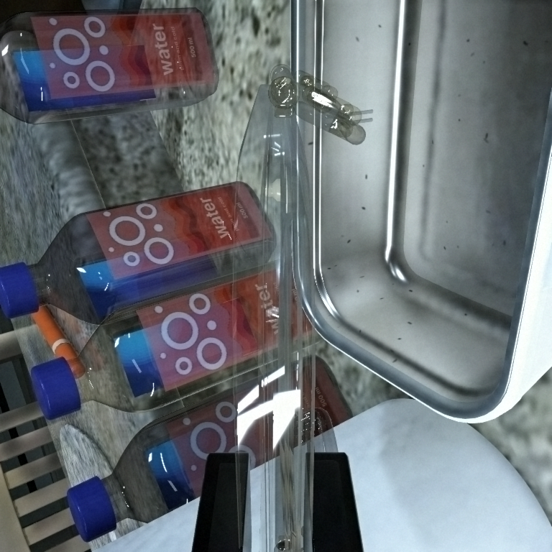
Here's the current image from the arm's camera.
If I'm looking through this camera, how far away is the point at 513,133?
Roughly 23.0 centimeters from the viewpoint.

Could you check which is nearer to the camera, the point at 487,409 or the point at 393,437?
The point at 487,409 is closer.

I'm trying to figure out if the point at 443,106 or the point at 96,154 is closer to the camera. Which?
Pretty sure it's the point at 443,106.

